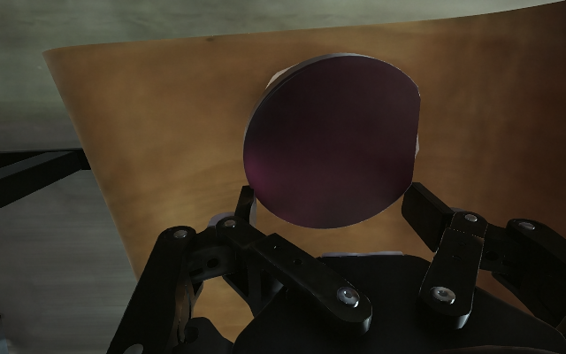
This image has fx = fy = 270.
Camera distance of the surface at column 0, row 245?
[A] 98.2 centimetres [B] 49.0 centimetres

[A]

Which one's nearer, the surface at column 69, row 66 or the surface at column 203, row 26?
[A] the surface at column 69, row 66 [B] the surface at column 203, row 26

[A]

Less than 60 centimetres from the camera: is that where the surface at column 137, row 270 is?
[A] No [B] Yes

[B]

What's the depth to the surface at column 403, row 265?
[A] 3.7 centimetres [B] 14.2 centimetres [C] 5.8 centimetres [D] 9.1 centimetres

[D]

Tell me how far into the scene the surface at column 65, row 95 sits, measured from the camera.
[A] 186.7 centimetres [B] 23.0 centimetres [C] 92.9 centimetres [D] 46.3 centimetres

[B]

